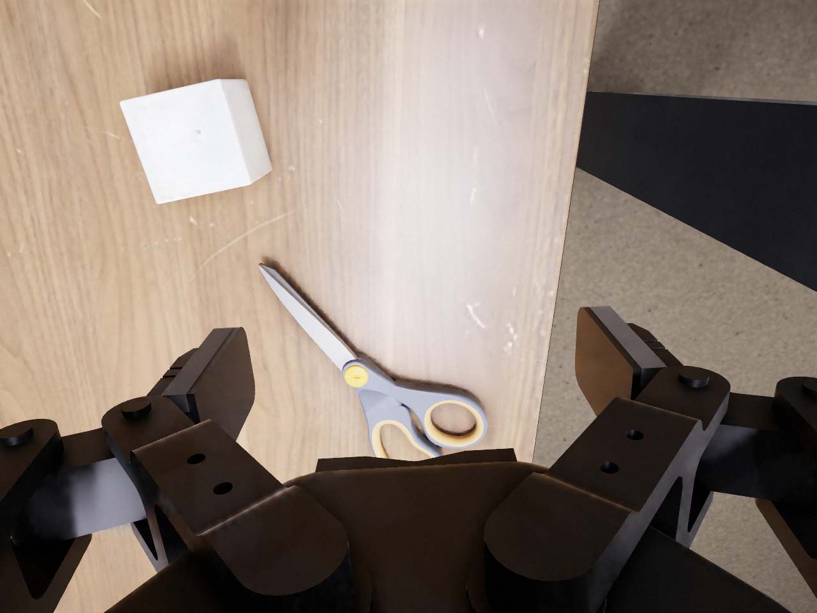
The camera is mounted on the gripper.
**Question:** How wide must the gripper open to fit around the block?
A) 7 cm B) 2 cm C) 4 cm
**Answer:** A) 7 cm

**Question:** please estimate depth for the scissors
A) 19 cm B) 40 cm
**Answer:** B) 40 cm

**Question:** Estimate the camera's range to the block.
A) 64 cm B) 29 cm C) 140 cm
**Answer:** B) 29 cm

